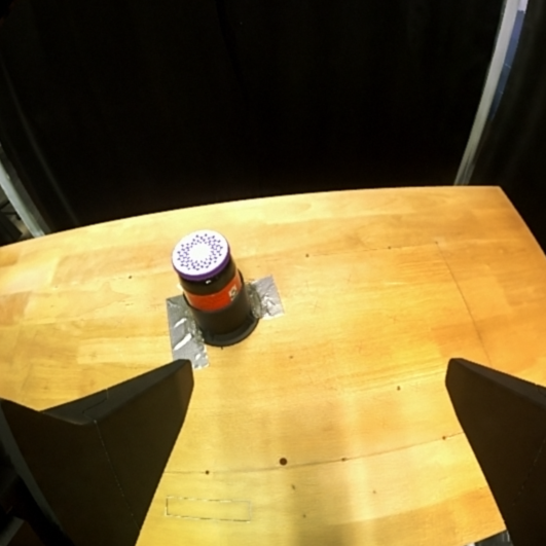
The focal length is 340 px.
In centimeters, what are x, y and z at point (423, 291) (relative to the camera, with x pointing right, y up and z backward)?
(22.2, -2.7, -46.6)

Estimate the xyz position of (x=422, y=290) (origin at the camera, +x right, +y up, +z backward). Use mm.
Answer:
(221, -25, -467)

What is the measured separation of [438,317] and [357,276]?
5.33 inches

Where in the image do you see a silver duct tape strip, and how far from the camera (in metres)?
(261,298), 0.480 metres

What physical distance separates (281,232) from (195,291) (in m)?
0.229

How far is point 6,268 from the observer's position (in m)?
0.574

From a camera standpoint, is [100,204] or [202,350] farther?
[100,204]

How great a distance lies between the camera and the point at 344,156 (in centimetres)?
84.3

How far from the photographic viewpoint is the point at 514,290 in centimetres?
45.0

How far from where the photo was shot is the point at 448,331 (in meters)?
0.423

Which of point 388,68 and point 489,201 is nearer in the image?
point 489,201

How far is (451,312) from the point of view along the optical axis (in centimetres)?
44.0

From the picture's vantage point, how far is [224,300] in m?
0.390

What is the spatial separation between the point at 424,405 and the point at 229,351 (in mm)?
260

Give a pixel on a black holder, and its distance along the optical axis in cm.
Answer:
[233, 326], 43.3 cm

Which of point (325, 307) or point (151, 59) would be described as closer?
point (325, 307)

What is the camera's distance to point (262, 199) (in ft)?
2.001

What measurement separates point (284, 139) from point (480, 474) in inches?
31.83

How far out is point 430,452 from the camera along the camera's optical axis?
329 mm
